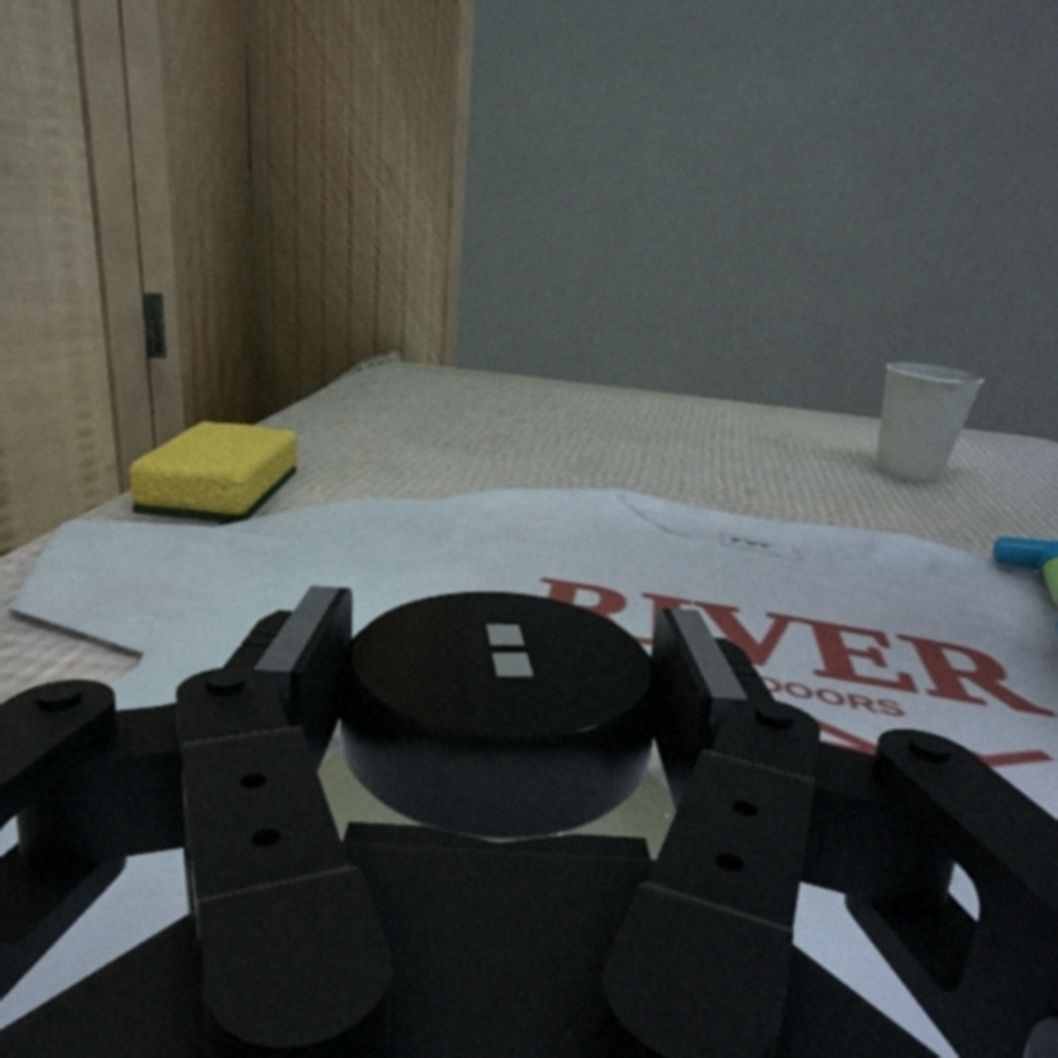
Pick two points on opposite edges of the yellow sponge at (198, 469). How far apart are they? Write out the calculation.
Real size ≈ 10.0 cm
Opposite edges: (132, 463), (290, 479)
Size in pixels = √((290 - 132)² + (479 - 463)²) = 159 px
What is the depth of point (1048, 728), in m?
0.341
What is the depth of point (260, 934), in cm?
5.9
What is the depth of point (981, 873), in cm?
8.8
